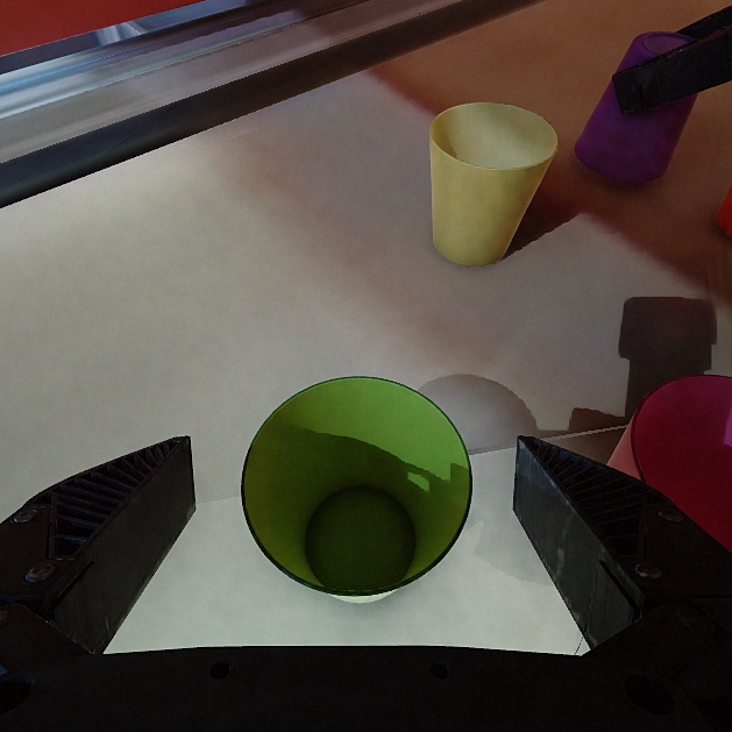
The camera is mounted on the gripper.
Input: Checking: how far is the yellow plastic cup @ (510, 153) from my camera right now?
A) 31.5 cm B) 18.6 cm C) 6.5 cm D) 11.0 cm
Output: A)
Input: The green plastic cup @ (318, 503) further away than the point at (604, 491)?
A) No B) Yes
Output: B)
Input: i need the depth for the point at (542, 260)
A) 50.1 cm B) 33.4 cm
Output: B)
